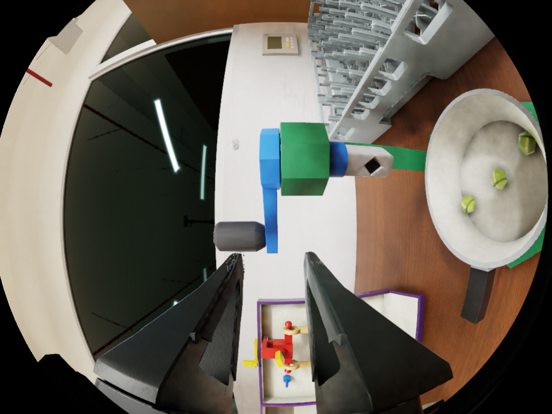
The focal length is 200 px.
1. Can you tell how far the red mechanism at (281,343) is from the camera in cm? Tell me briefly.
Around 25.5 centimetres.
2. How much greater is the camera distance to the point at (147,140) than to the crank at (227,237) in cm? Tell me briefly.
Estimated 46.1 centimetres.
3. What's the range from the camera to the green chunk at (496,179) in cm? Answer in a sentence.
That's 8.9 centimetres.
